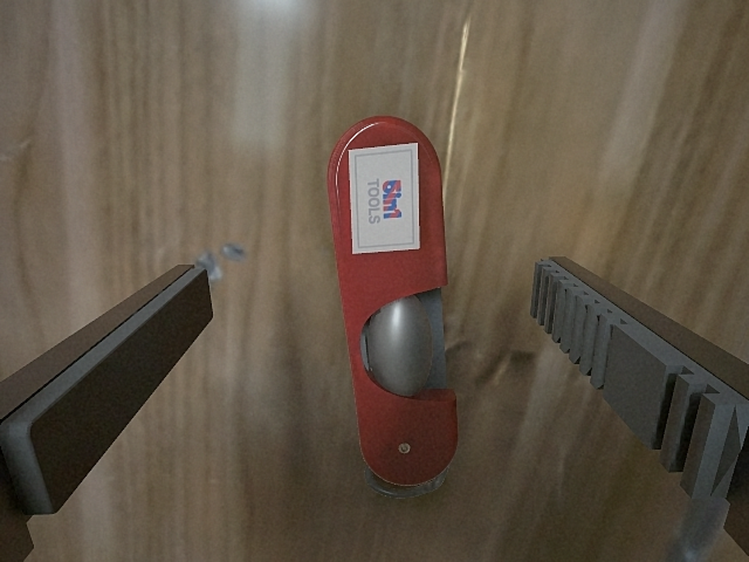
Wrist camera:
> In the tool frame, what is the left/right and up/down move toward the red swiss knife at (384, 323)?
Right by 4 mm, then down by 21 mm
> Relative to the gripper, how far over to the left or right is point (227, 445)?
Left by 58 mm
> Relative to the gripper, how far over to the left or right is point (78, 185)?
Left by 96 mm
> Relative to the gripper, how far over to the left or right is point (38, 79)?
Left by 102 mm
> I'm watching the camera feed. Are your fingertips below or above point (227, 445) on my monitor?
Above
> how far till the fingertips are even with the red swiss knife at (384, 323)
29 mm
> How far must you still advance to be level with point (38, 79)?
62 mm
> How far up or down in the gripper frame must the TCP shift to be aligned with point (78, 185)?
Up by 15 mm
